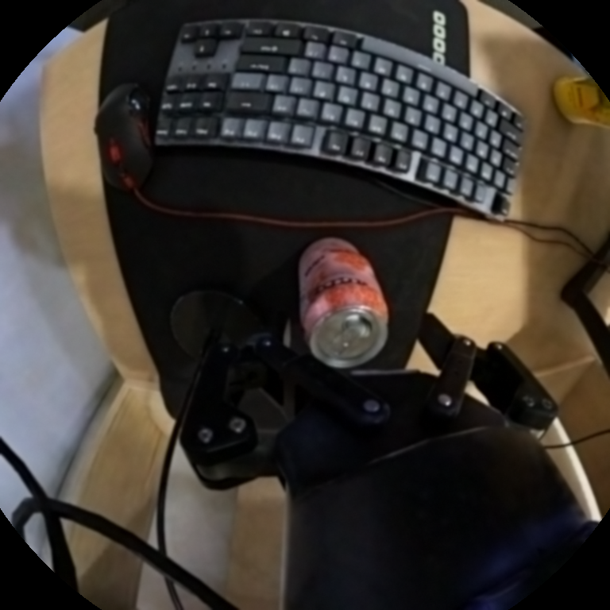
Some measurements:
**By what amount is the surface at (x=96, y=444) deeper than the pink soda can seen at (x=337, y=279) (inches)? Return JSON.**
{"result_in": 3.8}

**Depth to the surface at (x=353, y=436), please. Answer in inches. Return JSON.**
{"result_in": 2.6}

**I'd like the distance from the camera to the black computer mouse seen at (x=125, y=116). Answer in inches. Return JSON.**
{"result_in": 5.6}

